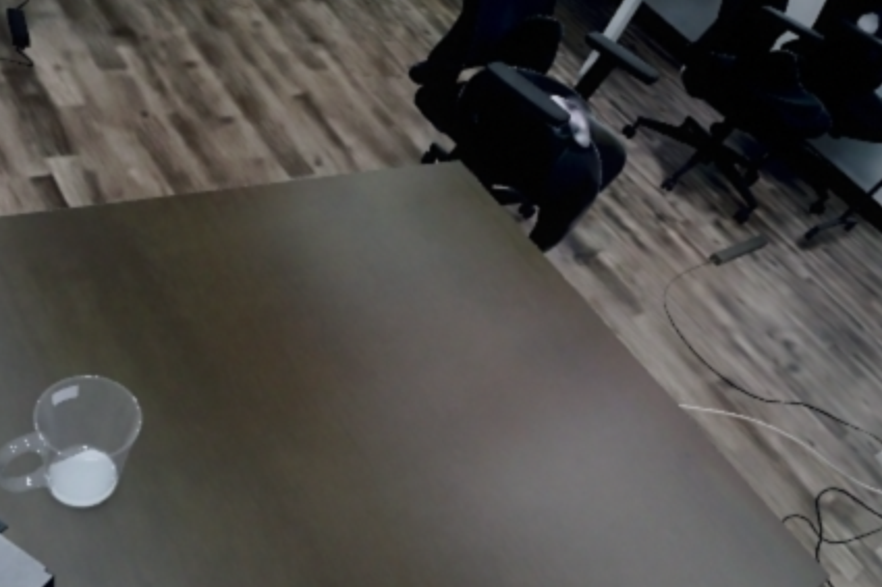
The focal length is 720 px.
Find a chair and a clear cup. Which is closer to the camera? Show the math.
Chair: at (463, 52), depth: about 195.0 cm
Clear cup: at (77, 440), depth: about 66.7 cm
Depths: 66.7 < 195.0
Closer to the camera: clear cup
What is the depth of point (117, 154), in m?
2.134
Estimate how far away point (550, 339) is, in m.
1.022
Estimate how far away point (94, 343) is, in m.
0.760
